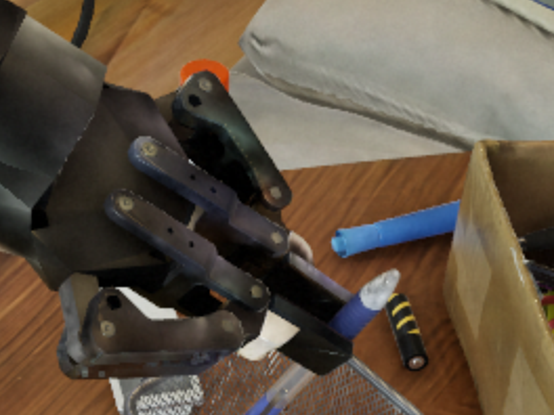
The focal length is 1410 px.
Range to point (154, 162)?
Answer:
19.4 inches
From where the camera stands, is point (105, 198) or point (412, 103) closer?
Answer:
Point (105, 198)
If I'm looking through this camera, how far away is point (158, 340)?
Answer:
18.2 inches
